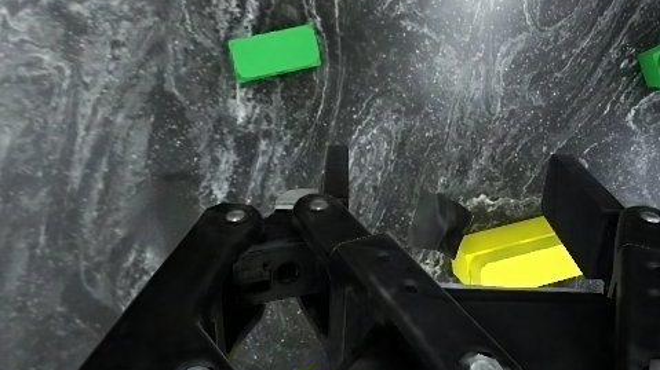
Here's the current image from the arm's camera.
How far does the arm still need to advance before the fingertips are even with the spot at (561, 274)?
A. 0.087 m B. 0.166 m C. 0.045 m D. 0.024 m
B. 0.166 m

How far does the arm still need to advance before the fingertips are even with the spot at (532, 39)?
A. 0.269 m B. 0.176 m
A. 0.269 m

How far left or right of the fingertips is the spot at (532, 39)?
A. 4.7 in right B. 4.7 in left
A. 4.7 in right

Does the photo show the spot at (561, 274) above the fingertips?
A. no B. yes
A. no

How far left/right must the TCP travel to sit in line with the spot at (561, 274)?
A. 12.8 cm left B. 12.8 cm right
B. 12.8 cm right

